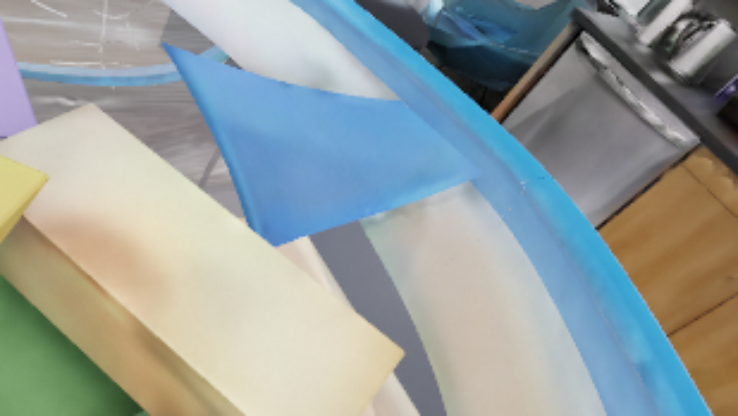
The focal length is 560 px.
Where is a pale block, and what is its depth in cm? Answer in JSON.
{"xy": [182, 266], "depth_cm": 12.0}
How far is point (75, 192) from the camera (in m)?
0.125
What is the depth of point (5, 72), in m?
0.165
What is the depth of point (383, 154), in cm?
15.4
